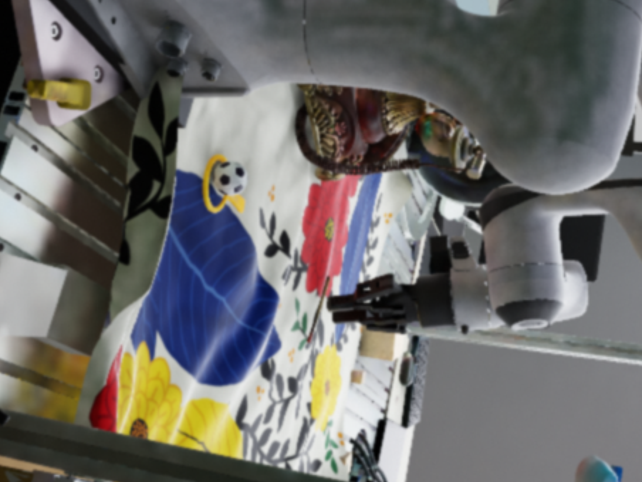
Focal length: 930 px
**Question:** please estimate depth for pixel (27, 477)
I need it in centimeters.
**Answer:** 68.4 centimetres

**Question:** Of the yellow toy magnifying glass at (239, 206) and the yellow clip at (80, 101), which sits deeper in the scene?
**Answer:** The yellow toy magnifying glass

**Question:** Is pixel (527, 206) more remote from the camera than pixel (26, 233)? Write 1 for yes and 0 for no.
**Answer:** 1

